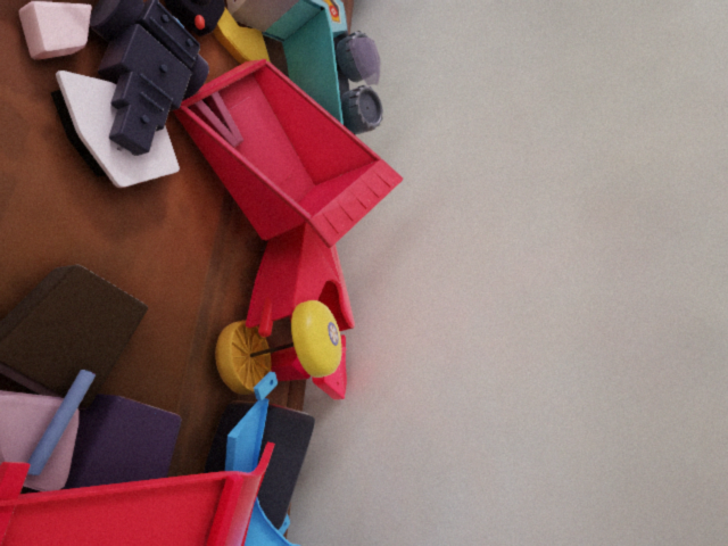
**Question:** Roughly how far is the pale pink block at (69, 26) from the dark navy blocky toy at (143, 92) in the actual scene?
**Answer:** Somewhere around 5.5 cm.

**Question:** Please tell me the depth of the surface at (646, 221) as seen from the camera.
**Answer:** Looks like 42.8 cm.

**Question:** I'm trying to tell which is farther from the camera, the pale pink block at (69, 26) or the red toy dump truck at (255, 185).
**Answer:** Farther: the red toy dump truck

**Question:** Checking: how far is the surface at (411, 542) from my camera right now?
**Answer:** It's 42.1 cm away.

